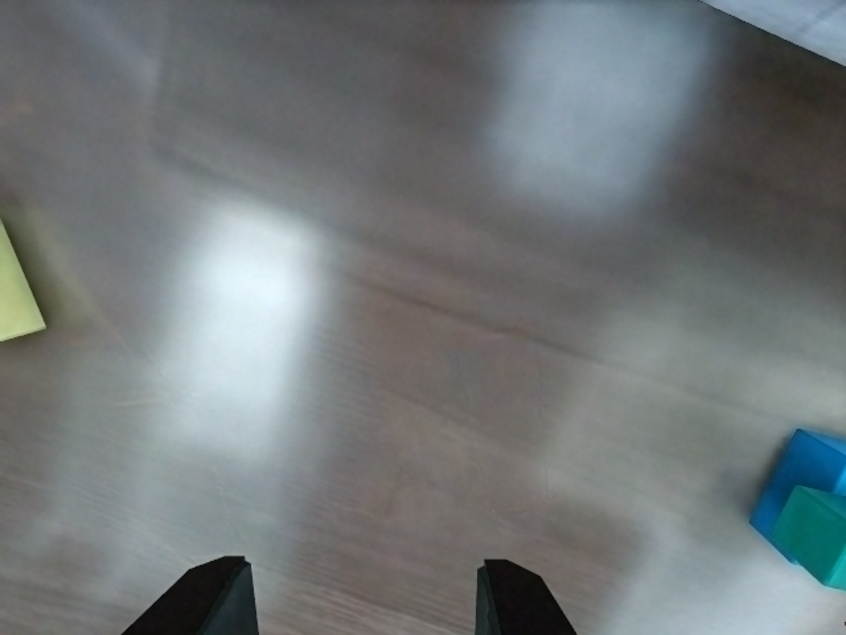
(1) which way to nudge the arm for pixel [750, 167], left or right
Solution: right
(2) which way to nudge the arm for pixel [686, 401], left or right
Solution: right
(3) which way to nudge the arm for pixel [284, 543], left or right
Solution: left
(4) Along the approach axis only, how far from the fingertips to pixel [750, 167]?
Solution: 4.7 inches
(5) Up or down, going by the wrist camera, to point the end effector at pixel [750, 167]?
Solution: up
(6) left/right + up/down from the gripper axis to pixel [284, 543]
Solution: 2.6 inches to the left; 3.9 inches down
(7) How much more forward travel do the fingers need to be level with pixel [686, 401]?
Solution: 4.7 inches
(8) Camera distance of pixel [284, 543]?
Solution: 9.3 inches
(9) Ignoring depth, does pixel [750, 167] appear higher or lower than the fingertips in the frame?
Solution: higher
